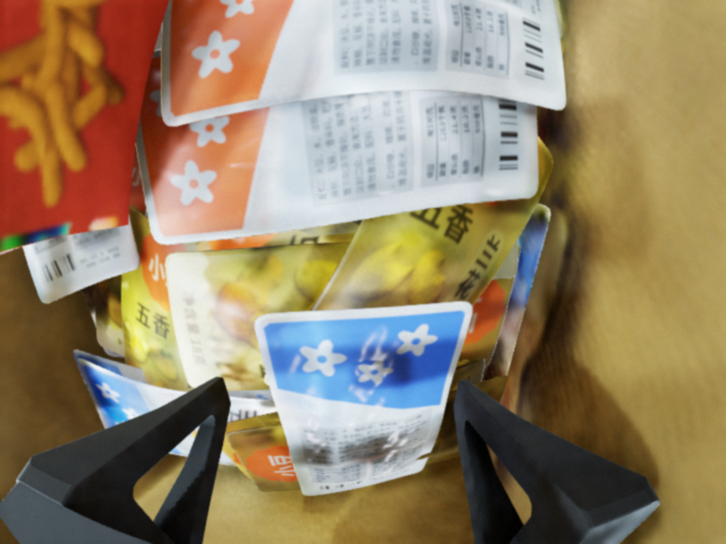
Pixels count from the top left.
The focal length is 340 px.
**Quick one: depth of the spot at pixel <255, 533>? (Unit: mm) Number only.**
131

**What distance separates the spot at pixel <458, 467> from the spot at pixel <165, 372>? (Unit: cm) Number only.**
16.3

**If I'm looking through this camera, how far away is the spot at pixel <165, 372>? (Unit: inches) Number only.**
5.2

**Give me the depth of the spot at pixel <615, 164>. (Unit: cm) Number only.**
6.9

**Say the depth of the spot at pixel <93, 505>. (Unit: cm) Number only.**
4.2

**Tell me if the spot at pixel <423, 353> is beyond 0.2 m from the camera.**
no

